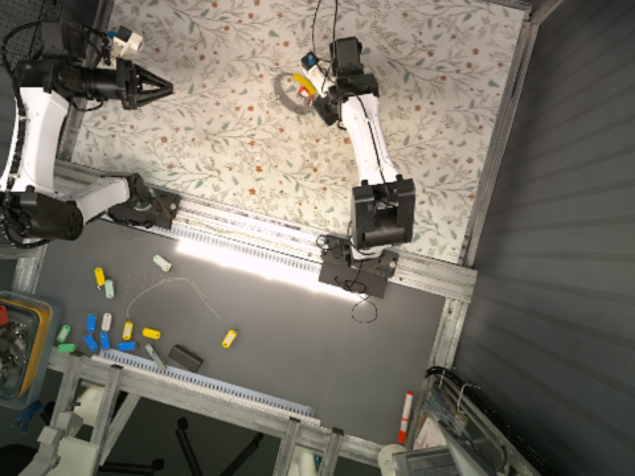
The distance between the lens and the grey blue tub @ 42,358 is 969 mm.
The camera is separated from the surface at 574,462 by 513 mm.
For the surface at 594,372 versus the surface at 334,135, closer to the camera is the surface at 594,372.
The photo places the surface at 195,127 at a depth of 1008 mm.
